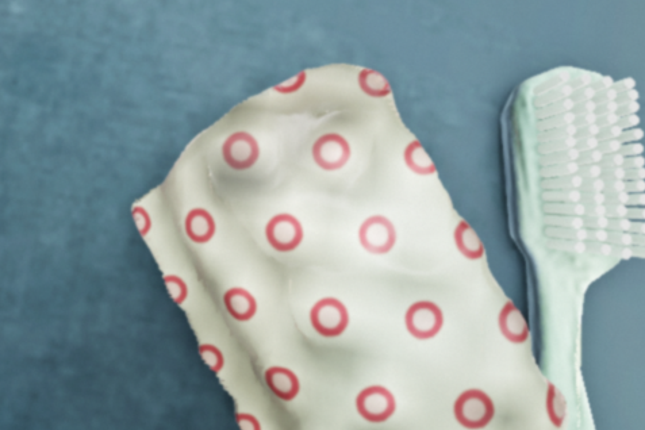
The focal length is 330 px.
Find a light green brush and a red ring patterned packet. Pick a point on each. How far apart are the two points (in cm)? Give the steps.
Light green brush: at (542, 184), depth ≈ 12.0 cm
Red ring patterned packet: at (322, 231), depth ≈ 9.4 cm
Offset across the image ≈ 8.2 cm
Depth offset = 12.0 - 9.4 = 2.6 cm
Straight-line distance = √(offset across the image² + depth offset²) = √(8.2² + 2.6²) = 8.6 cm
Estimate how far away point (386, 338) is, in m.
0.09
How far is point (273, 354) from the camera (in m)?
0.10
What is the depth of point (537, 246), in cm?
12.0
